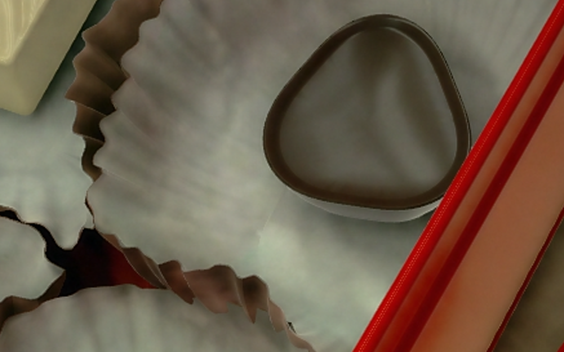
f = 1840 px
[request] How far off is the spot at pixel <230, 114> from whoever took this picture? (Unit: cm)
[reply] 30.7
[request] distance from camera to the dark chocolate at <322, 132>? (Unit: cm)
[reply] 29.2
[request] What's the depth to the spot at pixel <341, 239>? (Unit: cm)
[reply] 30.0
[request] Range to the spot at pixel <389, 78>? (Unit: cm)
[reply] 29.4
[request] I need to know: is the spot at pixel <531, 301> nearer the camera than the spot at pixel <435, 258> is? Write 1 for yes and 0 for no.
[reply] 0
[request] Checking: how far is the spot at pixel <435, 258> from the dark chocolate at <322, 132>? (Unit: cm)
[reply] 6.4
